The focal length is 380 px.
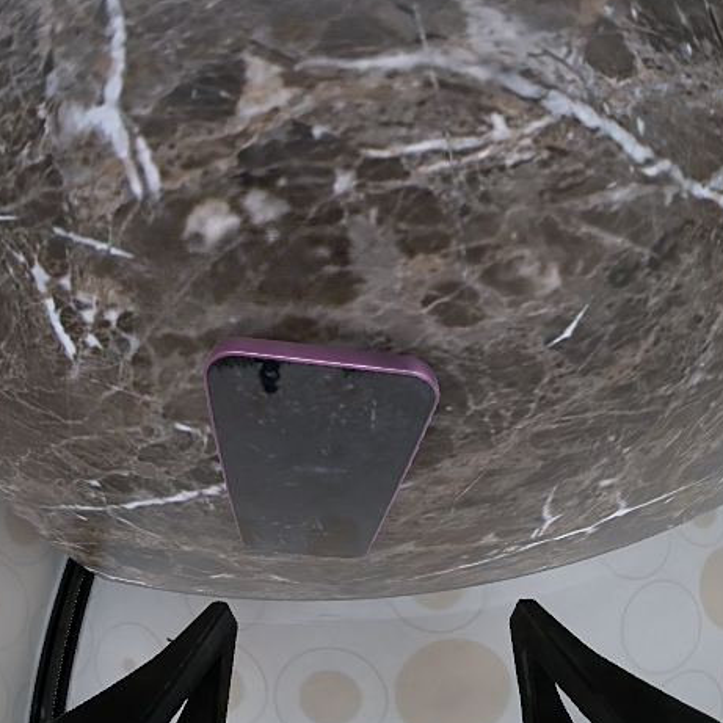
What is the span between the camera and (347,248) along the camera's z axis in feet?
0.301

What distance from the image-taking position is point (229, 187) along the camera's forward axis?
80 mm

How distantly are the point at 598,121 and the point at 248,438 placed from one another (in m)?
0.142

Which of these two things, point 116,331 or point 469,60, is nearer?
point 469,60

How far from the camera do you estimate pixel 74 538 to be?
8.97 inches

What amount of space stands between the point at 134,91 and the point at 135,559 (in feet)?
1.039

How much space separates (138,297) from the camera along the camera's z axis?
97 mm

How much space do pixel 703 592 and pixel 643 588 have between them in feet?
0.277

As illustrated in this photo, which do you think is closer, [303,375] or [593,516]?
[303,375]

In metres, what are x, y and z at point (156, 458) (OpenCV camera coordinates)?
(-0.092, 0.043, 0.147)

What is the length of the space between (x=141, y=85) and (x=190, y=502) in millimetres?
180

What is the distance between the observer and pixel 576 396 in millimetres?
128

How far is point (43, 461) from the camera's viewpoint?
0.155 m

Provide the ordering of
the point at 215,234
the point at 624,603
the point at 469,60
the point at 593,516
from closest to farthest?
the point at 469,60, the point at 215,234, the point at 593,516, the point at 624,603

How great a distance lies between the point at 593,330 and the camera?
10.9 centimetres

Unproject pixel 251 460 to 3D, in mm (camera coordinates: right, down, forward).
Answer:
(-40, 36, 131)

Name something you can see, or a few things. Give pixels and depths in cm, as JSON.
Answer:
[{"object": "black phone", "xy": [333, 454], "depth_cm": 12.8}]

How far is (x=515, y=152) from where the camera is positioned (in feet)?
0.247
